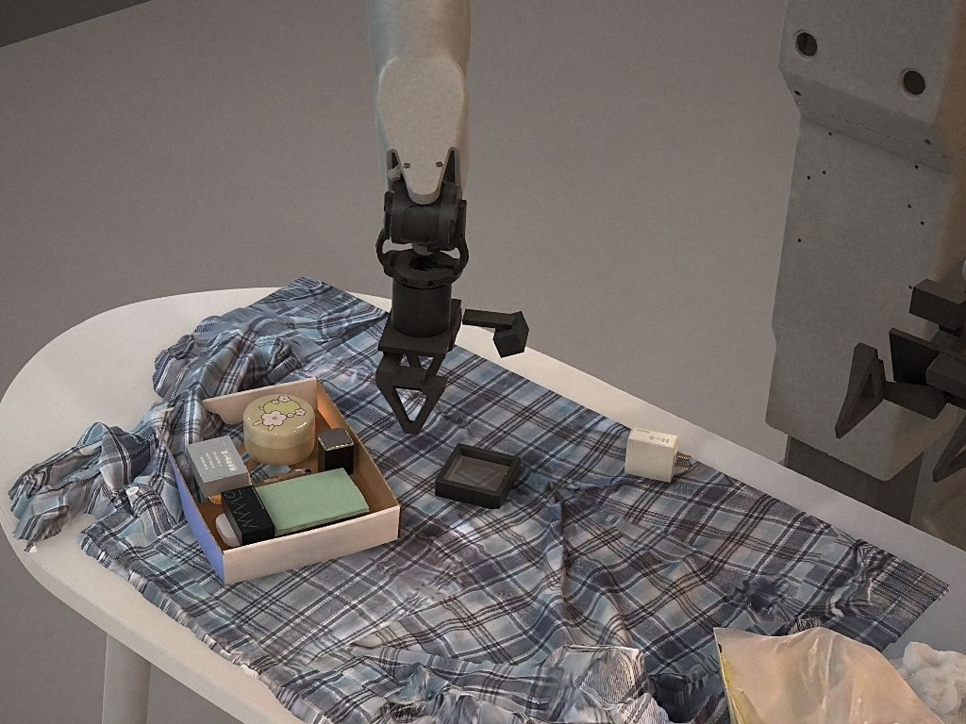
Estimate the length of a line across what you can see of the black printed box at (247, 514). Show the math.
Real size ~ 3.8 cm
Opposite edges: (230, 524), (265, 506)
Size in the image = sqrt((265 - 230)**2 + (524 - 506)**2) = 39 px
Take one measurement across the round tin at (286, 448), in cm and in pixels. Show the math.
Real size ~ 6.9 cm
Opposite edges: (246, 451), (313, 447)
Size in the image = sqrt((313 - 246)**2 + (451 - 447)**2) = 67 px
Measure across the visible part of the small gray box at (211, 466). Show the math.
Real size ~ 5.1 cm
Opposite edges: (192, 472), (241, 458)
Size in the image = sqrt((241 - 192)**2 + (472 - 458)**2) = 51 px
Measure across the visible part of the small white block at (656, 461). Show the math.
Real size ~ 5.0 cm
Opposite edges: (653, 478), (662, 432)
Size in the image = sqrt((662 - 653)**2 + (478 - 432)**2) = 47 px
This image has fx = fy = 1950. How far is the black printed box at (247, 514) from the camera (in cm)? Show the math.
Distance = focal length * real size / size in the image = 1950 * 3.8 / 39 = 190.0 cm
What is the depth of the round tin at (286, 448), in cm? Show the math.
Distance = focal length * real size / size in the image = 1950 * 6.9 / 67 = 200.8 cm
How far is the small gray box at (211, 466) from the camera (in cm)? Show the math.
Distance = focal length * real size / size in the image = 1950 * 5.1 / 51 = 195.0 cm
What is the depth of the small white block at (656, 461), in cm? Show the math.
Distance = focal length * real size / size in the image = 1950 * 5.0 / 47 = 207.4 cm
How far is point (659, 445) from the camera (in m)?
2.004
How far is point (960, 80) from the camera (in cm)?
183.7
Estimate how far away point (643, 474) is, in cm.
203.0
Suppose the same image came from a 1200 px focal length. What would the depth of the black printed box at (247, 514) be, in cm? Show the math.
Distance = focal length * real size / size in the image = 1200 * 3.8 / 39 = 116.9 cm
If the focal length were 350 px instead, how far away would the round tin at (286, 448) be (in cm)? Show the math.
Distance = focal length * real size / size in the image = 350 * 6.9 / 67 = 36.0 cm
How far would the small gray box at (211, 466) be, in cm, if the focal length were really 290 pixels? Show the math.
Distance = focal length * real size / size in the image = 290 * 5.1 / 51 = 29.0 cm
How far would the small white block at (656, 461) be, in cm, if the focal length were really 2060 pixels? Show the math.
Distance = focal length * real size / size in the image = 2060 * 5.0 / 47 = 219.1 cm
